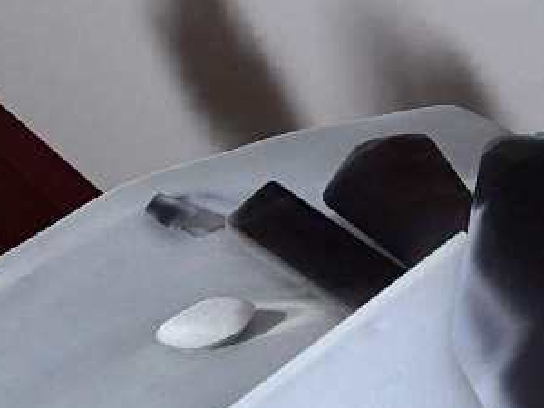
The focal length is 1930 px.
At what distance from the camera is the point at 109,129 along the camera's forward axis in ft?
7.98

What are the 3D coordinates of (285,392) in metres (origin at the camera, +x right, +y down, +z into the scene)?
(0.007, 0.099, 1.007)

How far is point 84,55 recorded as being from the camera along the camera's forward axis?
239.4cm

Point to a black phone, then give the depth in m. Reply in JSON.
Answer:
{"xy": [320, 240], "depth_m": 1.182}

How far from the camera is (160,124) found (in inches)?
89.44

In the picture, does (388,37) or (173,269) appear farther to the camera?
(388,37)

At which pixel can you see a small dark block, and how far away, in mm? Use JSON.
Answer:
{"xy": [160, 213], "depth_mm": 1245}

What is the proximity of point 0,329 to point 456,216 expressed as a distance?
28.8cm

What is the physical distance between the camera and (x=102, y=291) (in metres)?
1.20

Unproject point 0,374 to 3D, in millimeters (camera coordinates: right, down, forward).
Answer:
(-161, 101, 1154)

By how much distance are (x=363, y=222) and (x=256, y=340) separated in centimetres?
11.2

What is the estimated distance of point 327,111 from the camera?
6.135 feet

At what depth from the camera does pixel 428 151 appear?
119.9cm

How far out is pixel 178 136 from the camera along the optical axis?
223.9cm

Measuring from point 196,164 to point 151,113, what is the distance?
0.95 m

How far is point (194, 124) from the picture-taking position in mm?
2179

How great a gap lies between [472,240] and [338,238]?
0.18m
